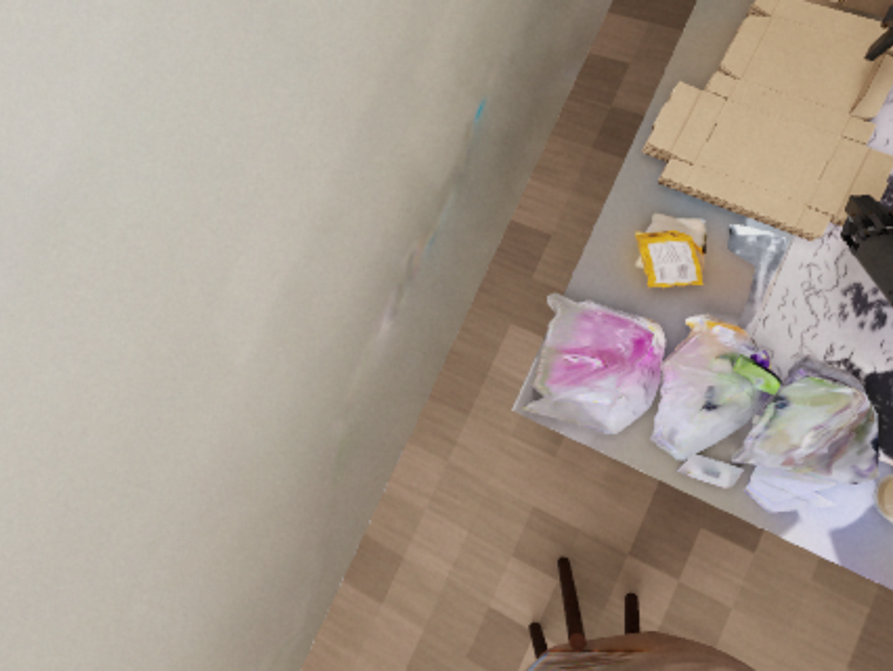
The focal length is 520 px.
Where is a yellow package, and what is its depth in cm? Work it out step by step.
Location: (661, 269)
Opposite edges: (668, 230), (672, 285)
Apparent size = sqrt((672 - 668)^2 + (285 - 230)^2) = 55 px
True size: about 8.6 cm
Depth = focal length * true size / apparent size = 520 * 8.6 / 55 = 81.3 cm
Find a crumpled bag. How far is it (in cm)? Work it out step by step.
Location: (816, 439)
Opposite edges: (803, 475), (826, 364)
Apparent size = sqrt((826 - 803)^2 + (475 - 364)^2) = 113 px
True size: about 16.8 cm
Depth = focal length * true size / apparent size = 520 * 16.8 / 113 = 77.3 cm
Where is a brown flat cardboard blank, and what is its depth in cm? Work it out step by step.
Location: (806, 59)
Opposite edges: (750, 209), (827, 6)
Apparent size = sqrt((827 - 750)^2 + (209 - 6)^2) = 217 px
True size: about 36.7 cm
Depth = focal length * true size / apparent size = 520 * 36.7 / 217 = 87.9 cm
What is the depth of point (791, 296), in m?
0.807
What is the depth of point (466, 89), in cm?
95.2
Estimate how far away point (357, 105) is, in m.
0.666
